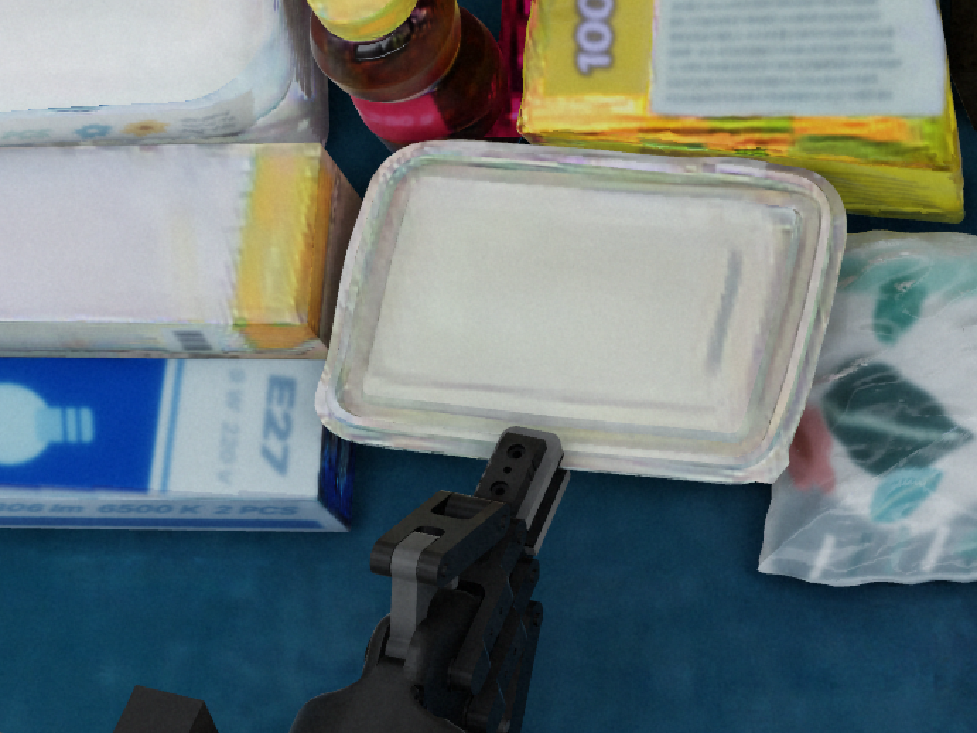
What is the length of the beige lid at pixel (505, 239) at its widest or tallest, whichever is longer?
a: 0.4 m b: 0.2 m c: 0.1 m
b

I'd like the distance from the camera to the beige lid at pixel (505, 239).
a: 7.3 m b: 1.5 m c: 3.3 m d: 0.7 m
b

